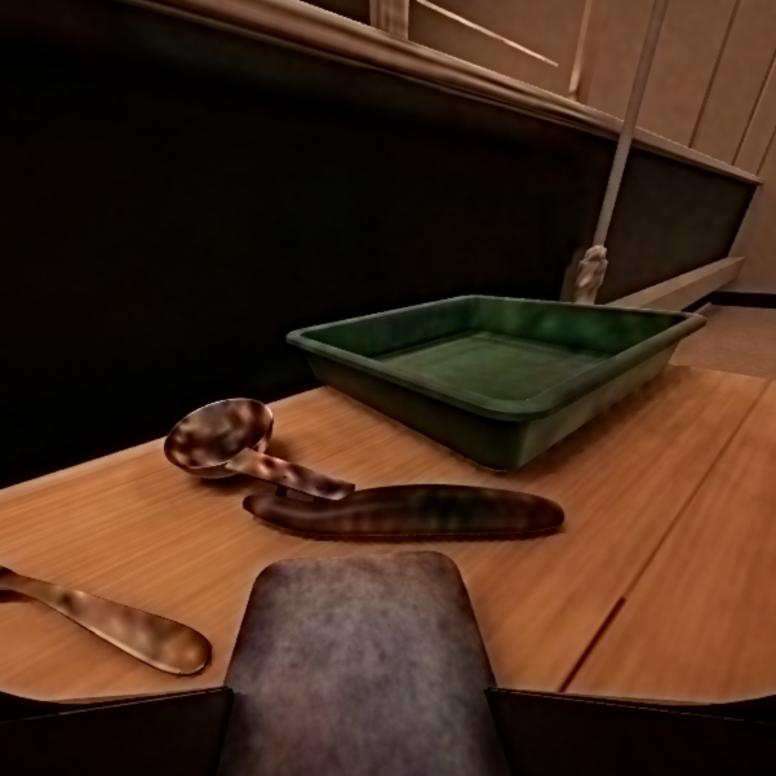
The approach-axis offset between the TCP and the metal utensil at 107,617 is 0.052 m.
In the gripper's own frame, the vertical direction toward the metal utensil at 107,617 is down.
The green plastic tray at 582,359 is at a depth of 0.401 m.
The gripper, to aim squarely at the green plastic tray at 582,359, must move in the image up.
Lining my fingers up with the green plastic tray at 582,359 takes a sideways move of 0.285 m right.
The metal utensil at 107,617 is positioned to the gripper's left.
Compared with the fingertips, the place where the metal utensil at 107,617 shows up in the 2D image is higher.
